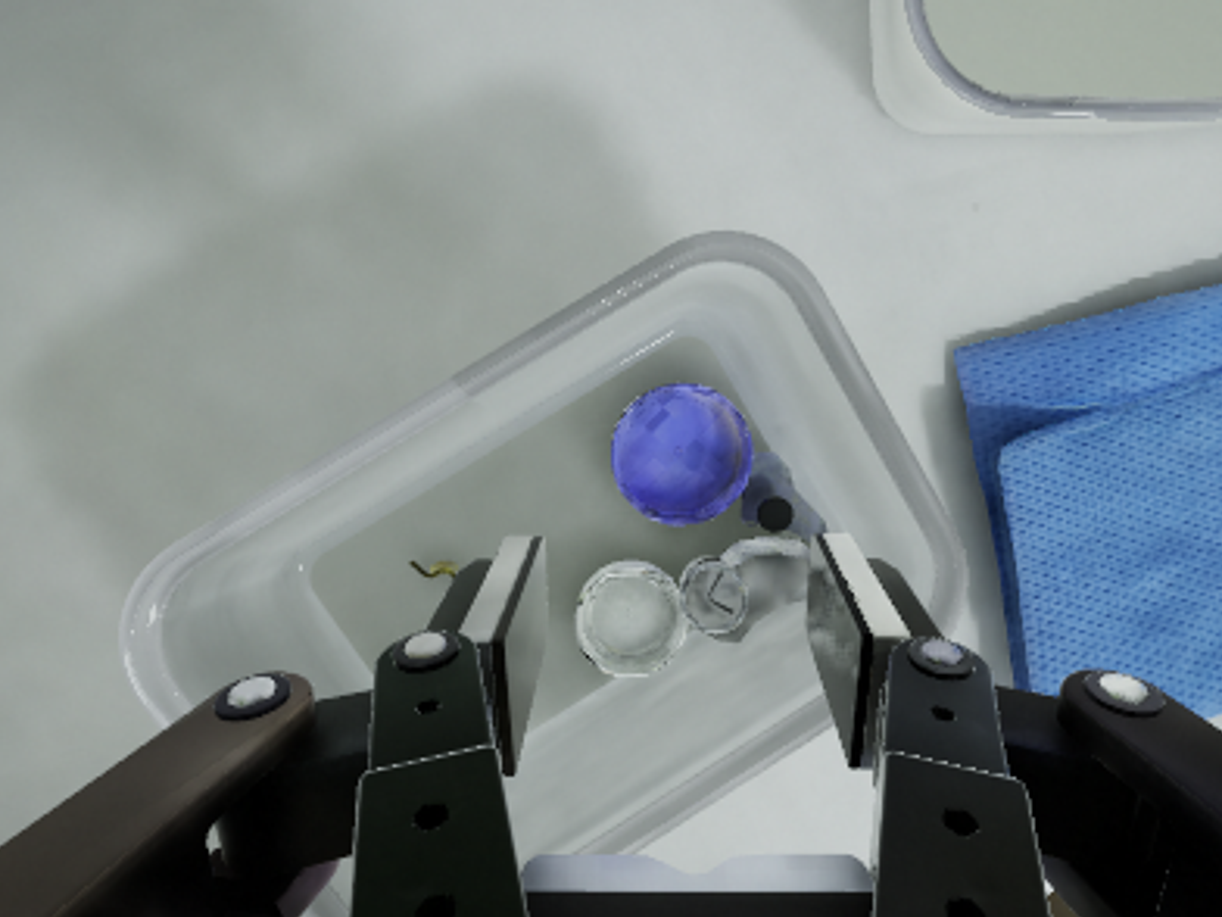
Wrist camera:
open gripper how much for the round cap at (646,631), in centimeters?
3.3
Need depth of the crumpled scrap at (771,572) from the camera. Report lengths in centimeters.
21.1
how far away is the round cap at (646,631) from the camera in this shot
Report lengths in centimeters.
21.8
